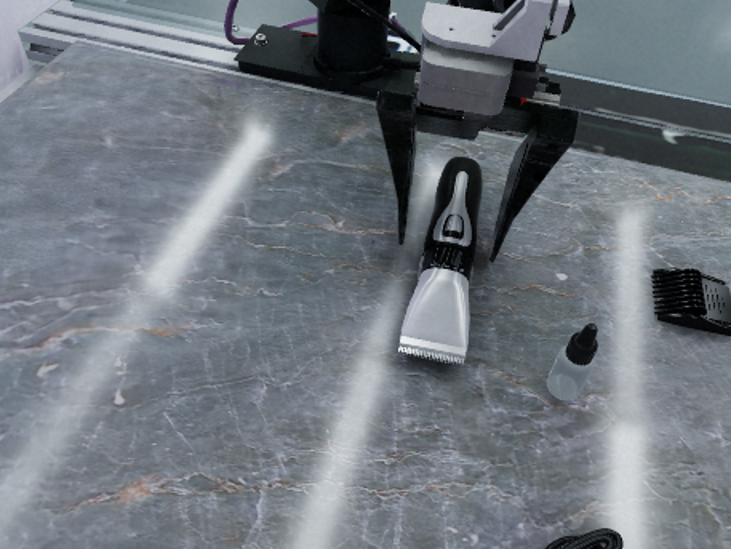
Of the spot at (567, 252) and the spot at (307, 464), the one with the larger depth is the spot at (567, 252).
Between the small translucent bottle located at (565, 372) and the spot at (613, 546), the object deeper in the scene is the small translucent bottle located at (565, 372).
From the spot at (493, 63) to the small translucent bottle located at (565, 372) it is 17.2 centimetres.
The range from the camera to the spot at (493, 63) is 29.9 centimetres.
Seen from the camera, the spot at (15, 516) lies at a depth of 32.4 centimetres.
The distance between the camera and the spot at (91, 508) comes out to 32.8 centimetres.
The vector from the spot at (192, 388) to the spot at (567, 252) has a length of 26.8 centimetres.
